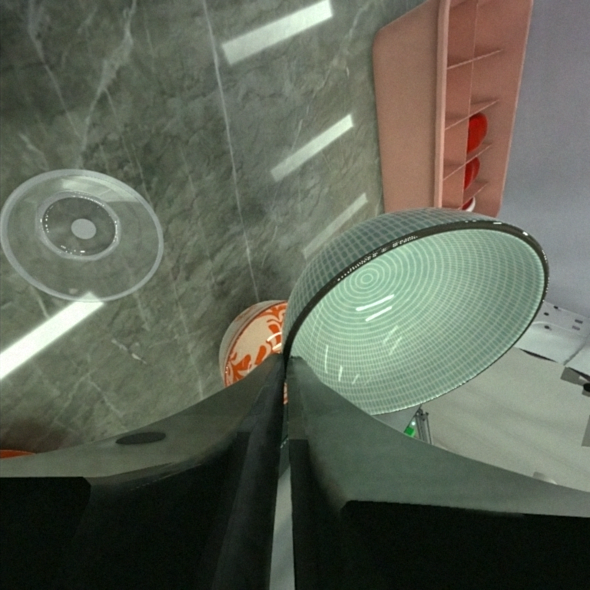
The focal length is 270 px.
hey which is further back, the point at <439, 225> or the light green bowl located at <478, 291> light green bowl located at <478, 291>
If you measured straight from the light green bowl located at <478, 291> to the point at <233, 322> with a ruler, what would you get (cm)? 18
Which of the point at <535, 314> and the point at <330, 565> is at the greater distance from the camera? point at <535, 314>
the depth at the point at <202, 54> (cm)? 20
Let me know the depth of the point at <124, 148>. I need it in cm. 18
